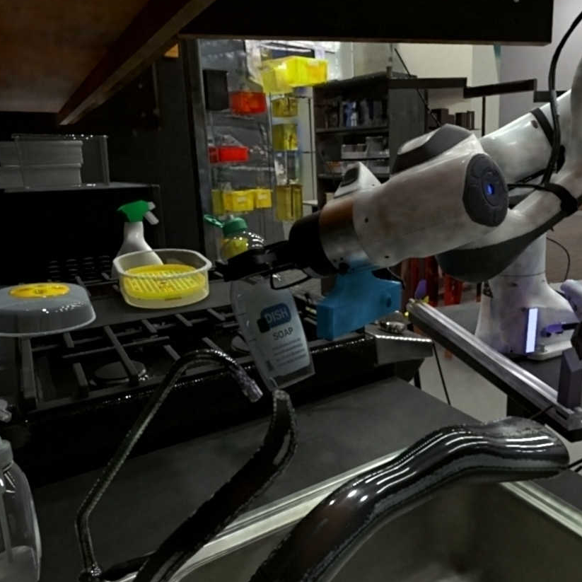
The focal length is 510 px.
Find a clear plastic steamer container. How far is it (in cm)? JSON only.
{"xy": [134, 294], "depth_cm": 97.9}
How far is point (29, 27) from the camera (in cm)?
65.0
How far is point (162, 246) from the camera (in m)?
1.474
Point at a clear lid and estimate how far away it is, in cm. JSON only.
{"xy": [70, 303], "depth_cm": 85.5}
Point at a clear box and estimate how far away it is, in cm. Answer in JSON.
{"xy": [65, 155], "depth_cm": 134.3}
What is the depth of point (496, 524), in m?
0.587
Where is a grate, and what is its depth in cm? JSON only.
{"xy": [87, 397], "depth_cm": 62.2}
